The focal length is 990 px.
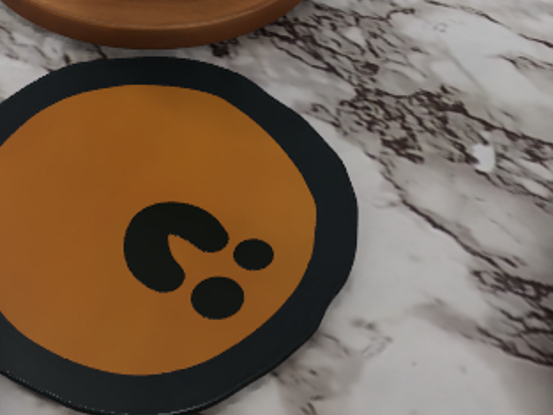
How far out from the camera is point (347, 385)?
18.1 centimetres

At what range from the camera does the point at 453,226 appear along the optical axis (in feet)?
0.68

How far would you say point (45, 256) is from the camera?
0.20 m

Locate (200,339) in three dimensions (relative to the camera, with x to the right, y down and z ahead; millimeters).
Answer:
(-13, 24, 183)

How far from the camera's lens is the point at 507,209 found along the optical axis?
0.687 ft

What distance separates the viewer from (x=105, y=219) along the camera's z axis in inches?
7.92

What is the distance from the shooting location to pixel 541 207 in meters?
0.21

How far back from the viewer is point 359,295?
194mm

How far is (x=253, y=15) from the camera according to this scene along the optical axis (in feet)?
0.79

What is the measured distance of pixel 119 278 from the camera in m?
0.19
